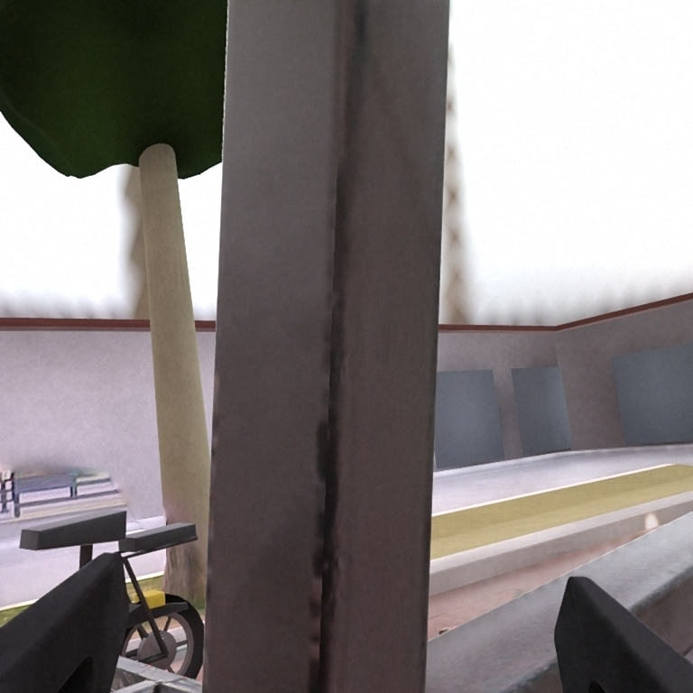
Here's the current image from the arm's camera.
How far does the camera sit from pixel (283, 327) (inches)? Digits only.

4.1

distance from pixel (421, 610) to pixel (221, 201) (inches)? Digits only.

3.2

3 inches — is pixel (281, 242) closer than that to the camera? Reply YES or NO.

NO

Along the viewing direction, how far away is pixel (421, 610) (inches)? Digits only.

4.6

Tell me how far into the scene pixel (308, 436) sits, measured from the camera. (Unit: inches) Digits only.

3.9

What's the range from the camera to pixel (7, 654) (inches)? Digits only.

2.9

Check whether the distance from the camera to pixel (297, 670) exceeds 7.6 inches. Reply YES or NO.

NO

